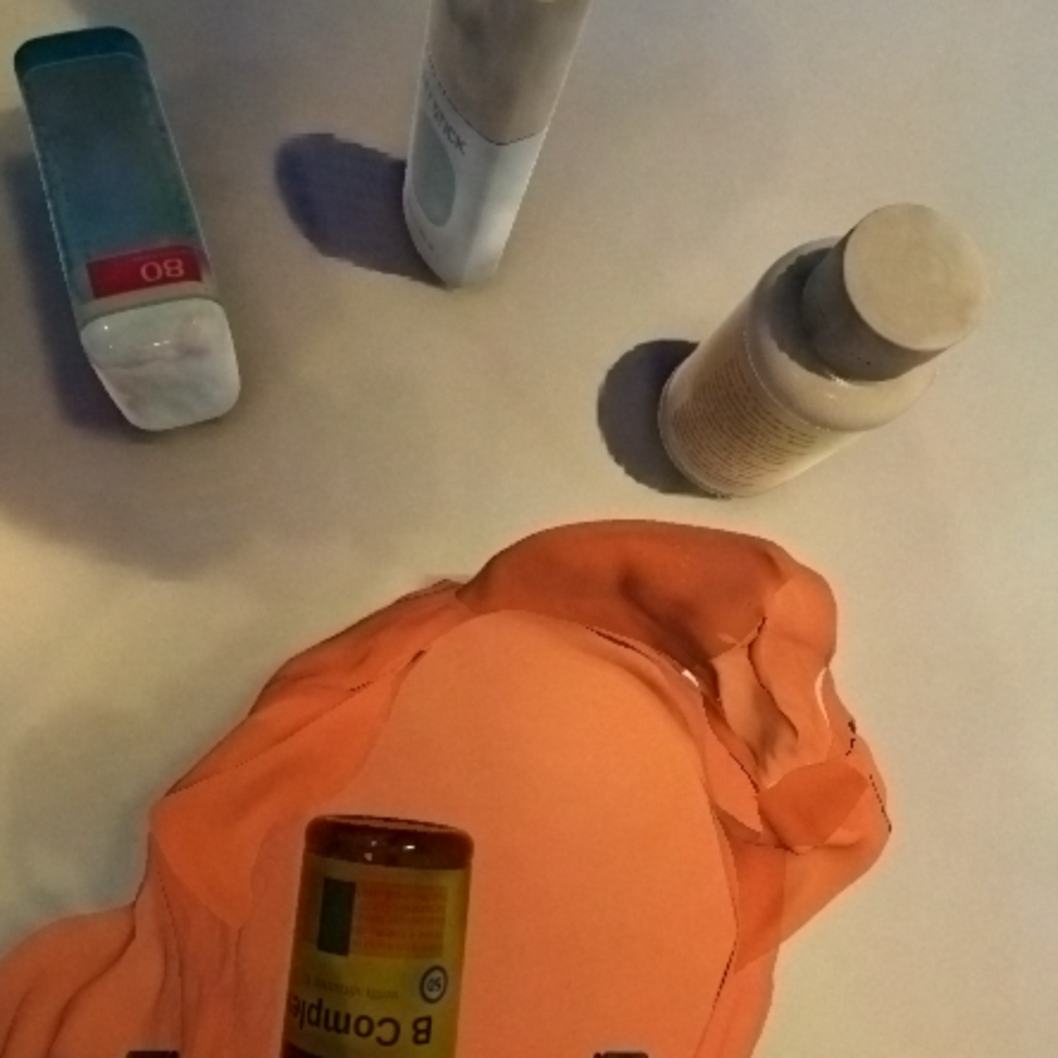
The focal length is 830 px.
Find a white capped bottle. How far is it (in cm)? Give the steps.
Location: (787, 399)
Edges: (729, 314), (840, 450)
Size in pixels = √((840 - 729)² + (450 - 314)²) = 176 px
Real size ≈ 5.3 cm
Depth = focal length · real size / size in pixels = 830 · 5.3 / 176 = 25.0 cm
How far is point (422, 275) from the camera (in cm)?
29.7
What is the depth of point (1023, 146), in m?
0.332
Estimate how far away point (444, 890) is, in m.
0.224
